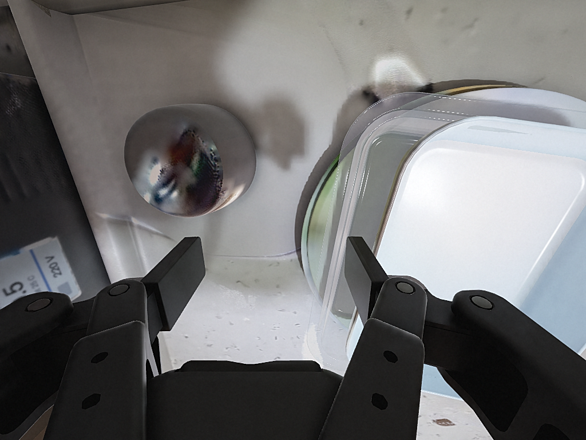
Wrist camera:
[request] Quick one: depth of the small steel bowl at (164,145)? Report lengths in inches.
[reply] 6.5
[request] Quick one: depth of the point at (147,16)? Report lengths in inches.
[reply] 7.6
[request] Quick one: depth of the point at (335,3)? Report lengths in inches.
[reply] 6.7
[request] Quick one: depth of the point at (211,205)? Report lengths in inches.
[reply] 7.1
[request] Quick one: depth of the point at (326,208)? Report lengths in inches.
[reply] 7.9
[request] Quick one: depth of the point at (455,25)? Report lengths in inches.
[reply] 6.5
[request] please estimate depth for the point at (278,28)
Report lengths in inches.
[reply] 7.1
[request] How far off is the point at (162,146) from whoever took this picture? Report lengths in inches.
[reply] 6.5
